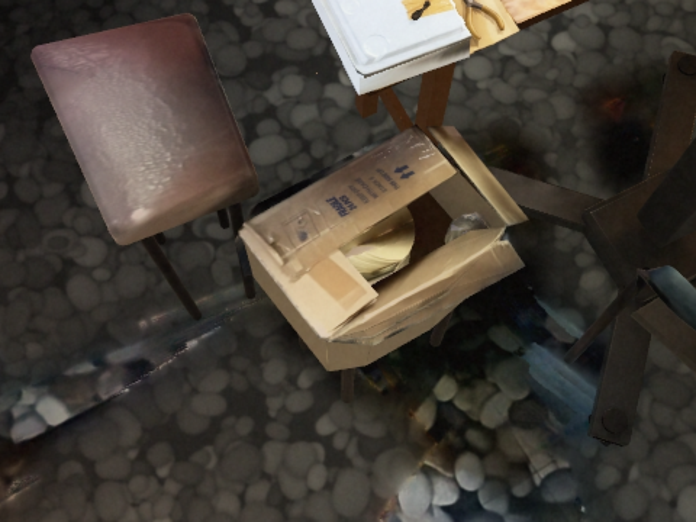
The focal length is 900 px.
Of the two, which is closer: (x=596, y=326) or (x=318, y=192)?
(x=318, y=192)

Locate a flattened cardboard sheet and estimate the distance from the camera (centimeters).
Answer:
[498,35], 154.3 centimeters

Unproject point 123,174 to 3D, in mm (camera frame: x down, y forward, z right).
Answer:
(-144, 1510, -374)

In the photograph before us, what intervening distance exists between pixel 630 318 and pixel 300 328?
0.865 m

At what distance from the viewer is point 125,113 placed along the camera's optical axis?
1549 millimetres

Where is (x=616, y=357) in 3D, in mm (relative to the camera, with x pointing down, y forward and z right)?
(221, 2070, 616)

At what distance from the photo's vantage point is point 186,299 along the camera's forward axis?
80.94 inches

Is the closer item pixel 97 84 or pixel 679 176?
pixel 97 84

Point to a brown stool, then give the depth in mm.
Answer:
(118,115), 1548 mm

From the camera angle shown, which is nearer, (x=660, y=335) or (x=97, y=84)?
(x=97, y=84)

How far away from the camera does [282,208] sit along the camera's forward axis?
5.131ft

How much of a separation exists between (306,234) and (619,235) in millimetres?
935

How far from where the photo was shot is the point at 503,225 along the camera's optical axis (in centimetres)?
158.6

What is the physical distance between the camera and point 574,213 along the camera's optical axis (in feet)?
7.200

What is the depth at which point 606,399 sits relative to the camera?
6.680 feet

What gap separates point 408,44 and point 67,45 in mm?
610

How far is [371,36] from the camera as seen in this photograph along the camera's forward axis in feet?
4.768

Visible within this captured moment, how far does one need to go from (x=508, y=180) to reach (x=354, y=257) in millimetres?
787

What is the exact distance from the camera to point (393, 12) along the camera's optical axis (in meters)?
1.470
